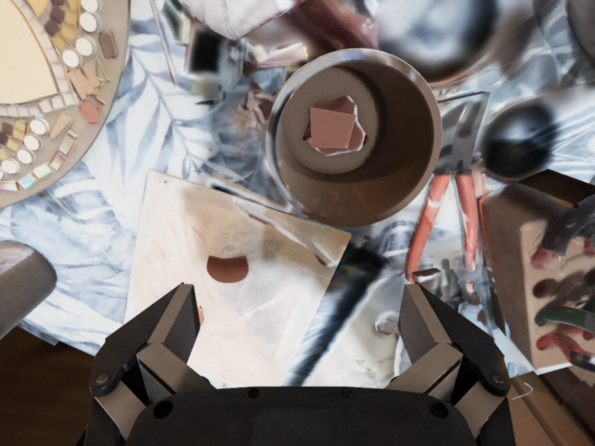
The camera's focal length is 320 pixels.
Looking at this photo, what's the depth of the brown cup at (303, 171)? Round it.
12 inches.

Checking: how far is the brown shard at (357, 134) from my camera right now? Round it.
12 inches.

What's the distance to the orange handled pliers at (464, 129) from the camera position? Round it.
11 inches.

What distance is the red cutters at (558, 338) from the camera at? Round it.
12 inches.

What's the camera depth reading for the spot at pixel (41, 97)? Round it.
12 inches.

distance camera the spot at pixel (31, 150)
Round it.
12 inches.

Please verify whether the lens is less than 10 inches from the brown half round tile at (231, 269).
No.

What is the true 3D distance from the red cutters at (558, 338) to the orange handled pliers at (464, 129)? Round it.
8 inches.

